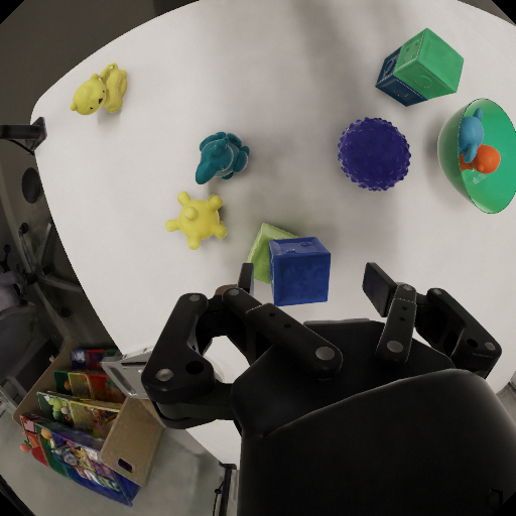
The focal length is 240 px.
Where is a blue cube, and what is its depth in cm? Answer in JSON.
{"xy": [288, 269], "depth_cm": 21.9}
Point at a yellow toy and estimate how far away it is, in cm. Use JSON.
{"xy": [207, 224], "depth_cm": 26.4}
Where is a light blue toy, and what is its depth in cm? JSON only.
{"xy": [471, 123], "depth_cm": 15.8}
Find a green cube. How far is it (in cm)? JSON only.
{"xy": [419, 72], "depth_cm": 14.9}
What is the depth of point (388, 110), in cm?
24.3
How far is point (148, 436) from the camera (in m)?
0.738
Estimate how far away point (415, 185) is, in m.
0.279
